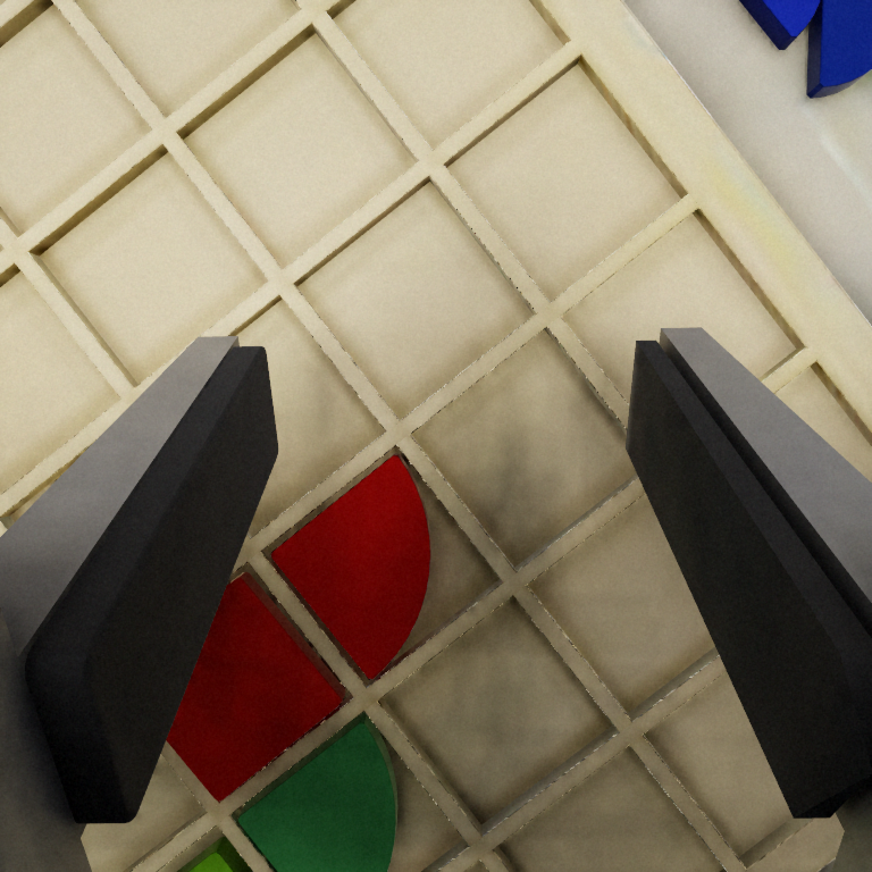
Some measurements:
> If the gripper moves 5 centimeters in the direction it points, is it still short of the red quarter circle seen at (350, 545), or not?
no
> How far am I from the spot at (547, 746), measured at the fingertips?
Close to 7.0 centimeters.
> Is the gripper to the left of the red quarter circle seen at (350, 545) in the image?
no
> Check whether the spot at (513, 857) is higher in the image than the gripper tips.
No.
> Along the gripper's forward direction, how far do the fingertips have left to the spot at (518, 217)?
Roughly 4.9 centimeters ahead of the tips.
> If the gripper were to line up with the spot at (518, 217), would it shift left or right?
right
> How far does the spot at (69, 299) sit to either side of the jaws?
5.9 centimeters to the left or so.
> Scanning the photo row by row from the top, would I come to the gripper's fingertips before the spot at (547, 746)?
Yes.
